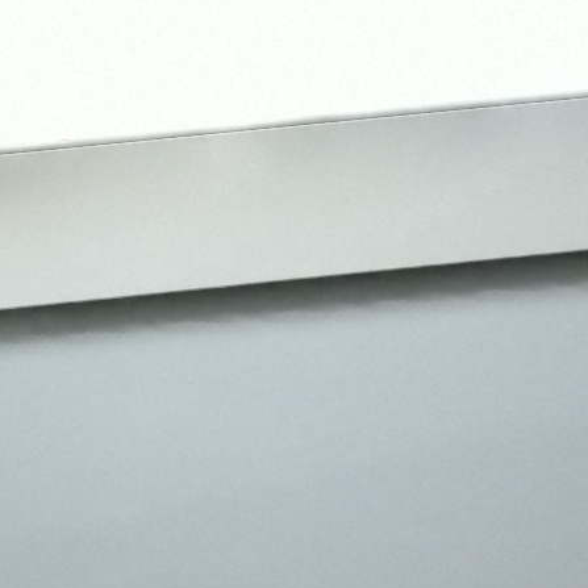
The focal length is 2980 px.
How far off is the surface at (343, 62) from whoever took this picture? Tell me briefly. -> Approximately 896 mm.
More than 600 mm between the camera and the surface at (140, 418)? (Y/N) -> Y
What's the length of the vector from the surface at (567, 445) to the surface at (140, 418)? Tell me briefly. -> Somewhere around 124 mm.
Depth estimate for the surface at (154, 351), please. Tell me briefly. -> Its depth is about 838 mm.
How far away does the surface at (567, 445) sit from the point where this was shot? Tell me briefly. -> The camera is 861 mm from the surface at (567, 445).
